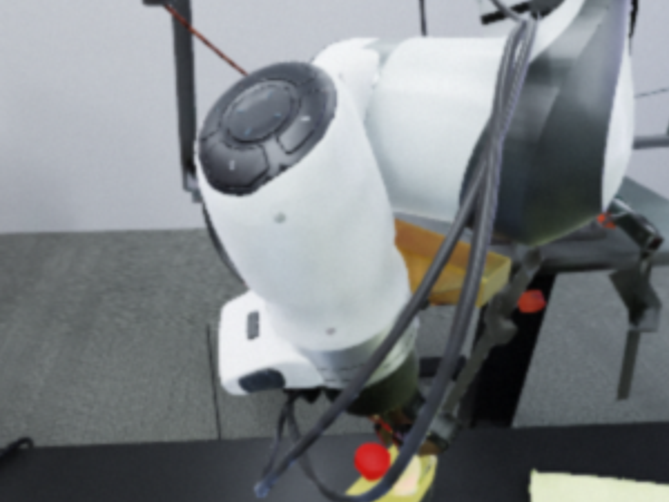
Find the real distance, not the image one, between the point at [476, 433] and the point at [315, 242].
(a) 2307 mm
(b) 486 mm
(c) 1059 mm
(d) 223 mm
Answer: b
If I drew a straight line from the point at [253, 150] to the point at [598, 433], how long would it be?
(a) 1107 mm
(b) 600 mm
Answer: b
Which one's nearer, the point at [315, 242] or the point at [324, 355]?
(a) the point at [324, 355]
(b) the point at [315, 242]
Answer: b
